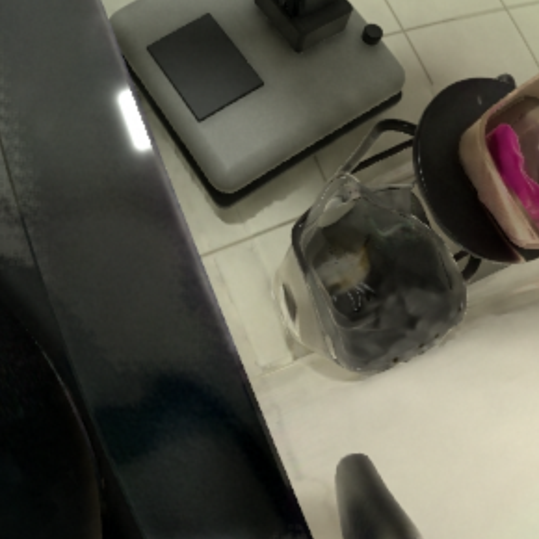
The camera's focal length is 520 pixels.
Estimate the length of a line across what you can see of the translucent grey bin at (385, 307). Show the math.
True size ≈ 23.6 cm
Edge pixels: (319, 192), (404, 362)
Apparent size = sqrt((404 - 319)^2 + (362 - 192)^2) = 190 px
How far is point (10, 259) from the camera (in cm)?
15.7
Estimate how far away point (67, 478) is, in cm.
12.1
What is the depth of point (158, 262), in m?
0.136
